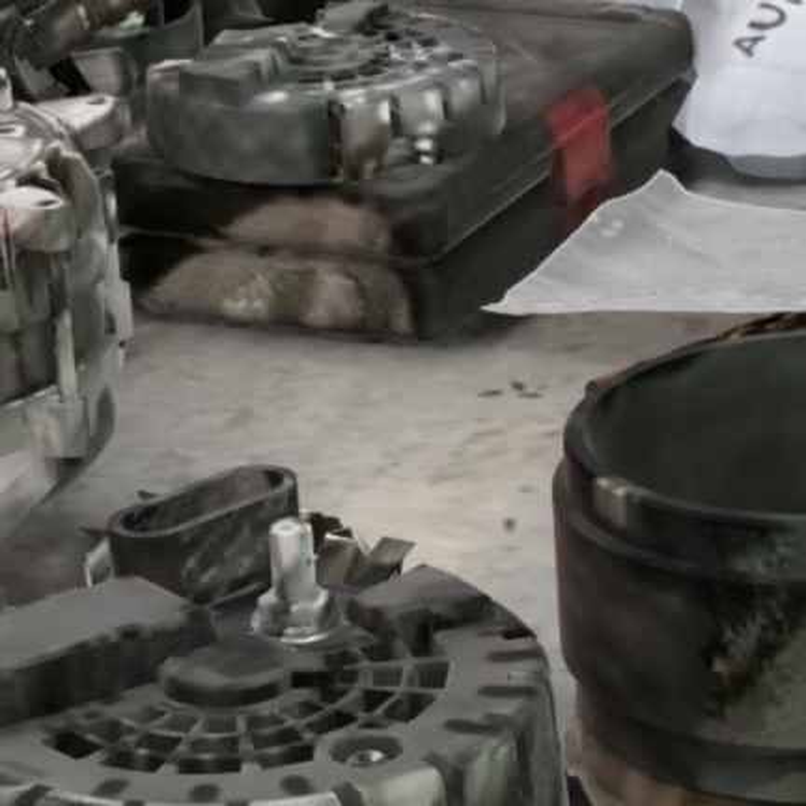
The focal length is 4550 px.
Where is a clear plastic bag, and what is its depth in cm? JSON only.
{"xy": [659, 224], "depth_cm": 146.9}
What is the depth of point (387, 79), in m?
1.405
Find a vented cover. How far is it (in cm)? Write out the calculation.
Position in the image: (252, 129)
Edge pixels: (145, 102), (499, 83)
Size in pixels = sqrt((499 - 145)**2 + (102 - 83)**2) = 355 px
Real size ~ 10.9 cm
Depth = focal length * real size / size in pixels = 4550 * 10.9 / 355 = 139.7 cm
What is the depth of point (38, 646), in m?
0.785
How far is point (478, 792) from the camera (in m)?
0.764
